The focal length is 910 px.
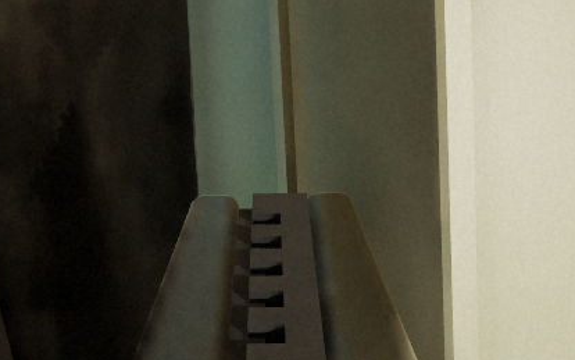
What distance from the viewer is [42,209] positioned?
0.421 meters

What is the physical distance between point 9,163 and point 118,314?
8.7 cm

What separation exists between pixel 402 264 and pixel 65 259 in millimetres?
381

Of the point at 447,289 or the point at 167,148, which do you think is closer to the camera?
the point at 447,289

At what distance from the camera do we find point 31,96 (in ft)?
1.363

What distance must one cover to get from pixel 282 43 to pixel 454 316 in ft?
0.151

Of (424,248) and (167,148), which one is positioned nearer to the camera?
(424,248)

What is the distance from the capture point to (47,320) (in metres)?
0.426

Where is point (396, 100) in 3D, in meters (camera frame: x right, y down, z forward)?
(0.007, -0.005, 0.061)

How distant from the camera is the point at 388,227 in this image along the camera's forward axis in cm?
6.4

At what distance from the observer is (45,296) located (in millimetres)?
425

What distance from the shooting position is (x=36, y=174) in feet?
1.375

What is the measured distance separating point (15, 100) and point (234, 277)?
380 millimetres

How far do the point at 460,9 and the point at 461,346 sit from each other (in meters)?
0.020

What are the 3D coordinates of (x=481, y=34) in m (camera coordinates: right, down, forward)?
(0.012, -0.009, 0.054)

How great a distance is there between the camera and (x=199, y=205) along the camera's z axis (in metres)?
0.066

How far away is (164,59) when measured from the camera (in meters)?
0.424

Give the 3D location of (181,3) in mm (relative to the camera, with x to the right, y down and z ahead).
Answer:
(-49, -82, 423)

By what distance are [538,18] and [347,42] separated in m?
0.020

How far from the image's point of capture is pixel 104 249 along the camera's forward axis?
1.403ft
